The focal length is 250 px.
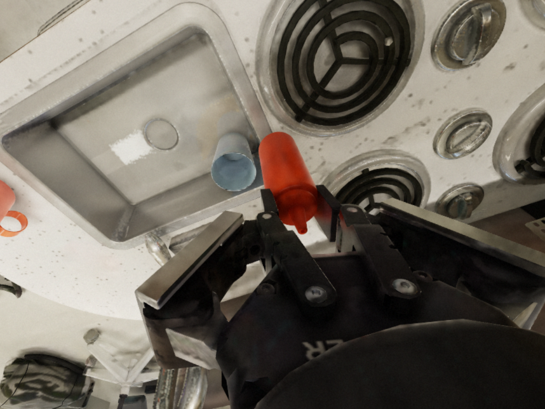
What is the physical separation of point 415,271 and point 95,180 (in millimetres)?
354

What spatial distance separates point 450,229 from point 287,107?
16.5 cm

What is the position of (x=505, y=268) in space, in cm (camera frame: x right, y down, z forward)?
(7.8, 2.1, 9.3)

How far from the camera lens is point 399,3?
191 millimetres

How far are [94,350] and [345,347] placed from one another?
1.88m

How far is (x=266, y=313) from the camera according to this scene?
75 mm

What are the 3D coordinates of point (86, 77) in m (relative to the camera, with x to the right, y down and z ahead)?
(-0.153, -0.104, 0.193)

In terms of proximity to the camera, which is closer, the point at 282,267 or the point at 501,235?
the point at 282,267

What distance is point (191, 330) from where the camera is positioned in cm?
7.4

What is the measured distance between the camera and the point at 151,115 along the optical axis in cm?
28.1

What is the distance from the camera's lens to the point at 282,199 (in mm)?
154

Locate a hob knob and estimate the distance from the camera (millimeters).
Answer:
(465, 37), 207 millimeters

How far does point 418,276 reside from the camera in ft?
0.29

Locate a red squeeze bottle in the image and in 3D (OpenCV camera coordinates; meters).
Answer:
[274,153], at (0.001, -0.039, 0.188)

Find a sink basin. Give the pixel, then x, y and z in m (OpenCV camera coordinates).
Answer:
(159,104), at (-0.130, -0.114, 0.275)

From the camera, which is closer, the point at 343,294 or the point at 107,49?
the point at 343,294

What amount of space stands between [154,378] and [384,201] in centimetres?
198.5

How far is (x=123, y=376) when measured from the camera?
1.48 m

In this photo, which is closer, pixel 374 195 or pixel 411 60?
pixel 411 60

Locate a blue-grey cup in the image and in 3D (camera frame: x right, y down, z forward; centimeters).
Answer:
[241, 170], at (-4.0, -4.3, 30.9)

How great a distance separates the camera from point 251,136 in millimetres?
314
